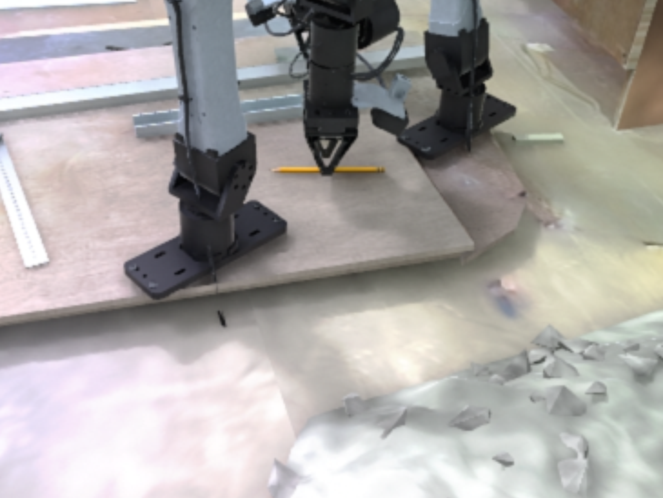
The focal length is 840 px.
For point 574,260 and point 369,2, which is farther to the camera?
point 574,260

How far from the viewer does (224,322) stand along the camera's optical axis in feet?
3.211

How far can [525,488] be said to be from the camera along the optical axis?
732 mm

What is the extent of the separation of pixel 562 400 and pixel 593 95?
78.7 cm

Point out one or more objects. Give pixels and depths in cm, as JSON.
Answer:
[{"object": "long light-grey bar", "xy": [8, 109], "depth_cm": 120.9}]

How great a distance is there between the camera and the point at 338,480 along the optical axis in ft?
2.552

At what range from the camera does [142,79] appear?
4.368 feet

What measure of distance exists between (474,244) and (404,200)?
117 mm

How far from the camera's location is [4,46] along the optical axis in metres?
1.487

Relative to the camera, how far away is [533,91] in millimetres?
1448

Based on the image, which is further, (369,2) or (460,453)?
(369,2)

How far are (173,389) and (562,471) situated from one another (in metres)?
0.407

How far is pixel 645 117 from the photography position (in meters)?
1.362

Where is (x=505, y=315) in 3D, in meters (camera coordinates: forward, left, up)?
(1.022, -0.208, -0.079)

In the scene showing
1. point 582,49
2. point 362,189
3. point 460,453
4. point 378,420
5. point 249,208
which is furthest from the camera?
point 582,49

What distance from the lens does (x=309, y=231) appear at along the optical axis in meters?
1.049

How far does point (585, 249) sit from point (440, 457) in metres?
0.476

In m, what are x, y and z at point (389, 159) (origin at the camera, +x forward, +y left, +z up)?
(1.182, -0.080, 0.125)
